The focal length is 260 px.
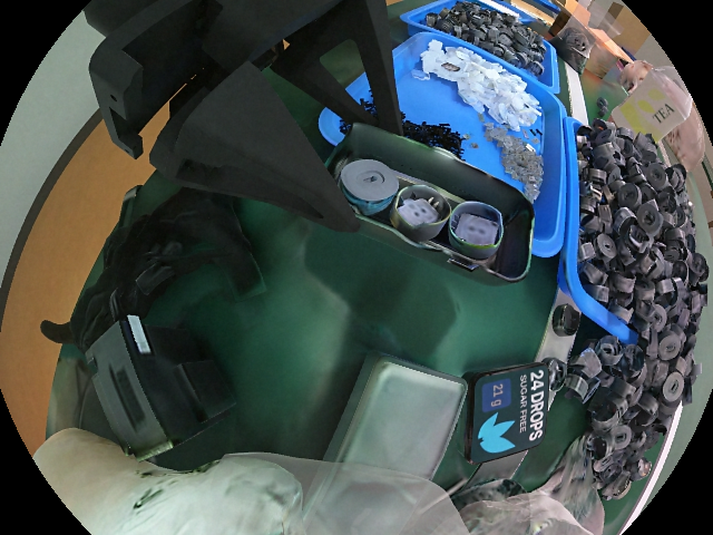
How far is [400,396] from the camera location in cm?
11.0

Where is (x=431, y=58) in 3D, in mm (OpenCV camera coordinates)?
(91, -253, 234)

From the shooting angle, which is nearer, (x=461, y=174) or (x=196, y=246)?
(x=461, y=174)

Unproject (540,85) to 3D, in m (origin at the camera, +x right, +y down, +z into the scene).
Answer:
(0.250, -0.247, 0.226)

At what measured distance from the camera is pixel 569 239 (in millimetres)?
158

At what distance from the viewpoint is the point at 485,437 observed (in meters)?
0.13

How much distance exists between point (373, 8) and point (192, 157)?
8.3 cm

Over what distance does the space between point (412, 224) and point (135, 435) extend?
0.18 m

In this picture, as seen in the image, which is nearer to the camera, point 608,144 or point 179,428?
point 179,428

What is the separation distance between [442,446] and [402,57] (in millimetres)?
348

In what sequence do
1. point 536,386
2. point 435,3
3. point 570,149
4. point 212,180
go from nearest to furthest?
1. point 212,180
2. point 536,386
3. point 570,149
4. point 435,3

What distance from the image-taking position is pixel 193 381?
0.388 feet

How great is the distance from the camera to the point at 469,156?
0.689ft

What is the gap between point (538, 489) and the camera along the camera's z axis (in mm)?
130

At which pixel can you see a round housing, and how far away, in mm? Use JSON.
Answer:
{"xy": [426, 216], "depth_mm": 120}

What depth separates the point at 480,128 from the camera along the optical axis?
22.3 cm

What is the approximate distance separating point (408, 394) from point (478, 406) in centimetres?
6.3

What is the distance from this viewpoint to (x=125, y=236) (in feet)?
0.47
